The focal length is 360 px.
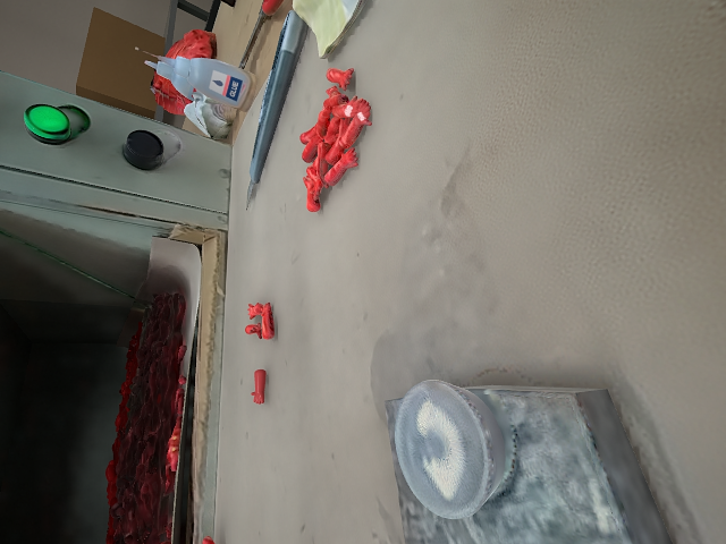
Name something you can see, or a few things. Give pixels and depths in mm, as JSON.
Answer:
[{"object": "small round container", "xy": [446, 460], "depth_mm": 79}, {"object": "glue bottle", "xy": [239, 85], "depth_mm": 333}]

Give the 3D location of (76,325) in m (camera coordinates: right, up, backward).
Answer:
(-0.529, -0.099, -0.670)

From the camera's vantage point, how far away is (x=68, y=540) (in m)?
0.742

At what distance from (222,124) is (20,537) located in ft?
2.976

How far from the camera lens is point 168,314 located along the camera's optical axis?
44.2cm

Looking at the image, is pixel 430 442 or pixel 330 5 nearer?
pixel 430 442

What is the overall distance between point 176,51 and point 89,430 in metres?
0.805

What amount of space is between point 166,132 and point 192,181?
0.054 m

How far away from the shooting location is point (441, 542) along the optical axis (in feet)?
0.285

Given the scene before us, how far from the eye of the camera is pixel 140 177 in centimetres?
32.3

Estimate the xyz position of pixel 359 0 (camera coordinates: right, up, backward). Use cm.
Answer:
(-0.2, 13.3, -17.8)

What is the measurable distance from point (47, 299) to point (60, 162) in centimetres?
31.9

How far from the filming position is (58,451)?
0.772 metres

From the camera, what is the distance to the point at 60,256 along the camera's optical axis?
37.1 centimetres

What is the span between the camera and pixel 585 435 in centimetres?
6.5

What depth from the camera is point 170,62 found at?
31.2 cm

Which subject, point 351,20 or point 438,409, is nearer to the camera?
point 438,409
